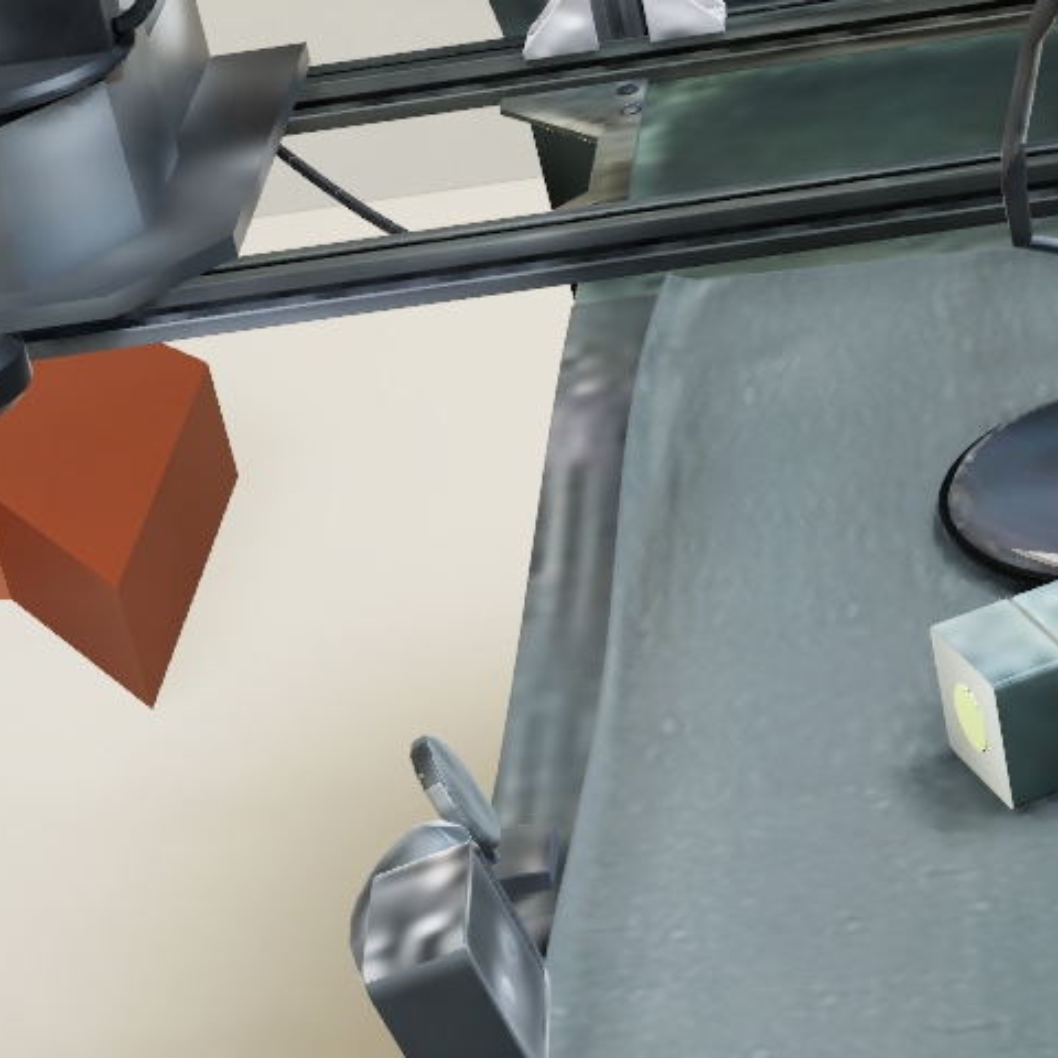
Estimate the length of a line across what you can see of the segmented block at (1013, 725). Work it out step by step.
Real span ≈ 5.2 cm
Endpoints: (993, 604), (1027, 804)
Span in pixels = √((1027 - 993)² + (804 - 604)²) = 203 px
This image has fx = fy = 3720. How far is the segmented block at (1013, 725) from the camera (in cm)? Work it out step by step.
Distance = focal length · real span / span in pixels = 3720 · 5.2 / 203 = 95.3 cm
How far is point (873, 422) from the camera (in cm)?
113.0
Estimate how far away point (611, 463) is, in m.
1.14
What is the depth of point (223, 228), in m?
1.28
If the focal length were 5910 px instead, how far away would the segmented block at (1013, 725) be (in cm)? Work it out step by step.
Distance = focal length · real span / span in pixels = 5910 · 5.2 / 203 = 151.4 cm
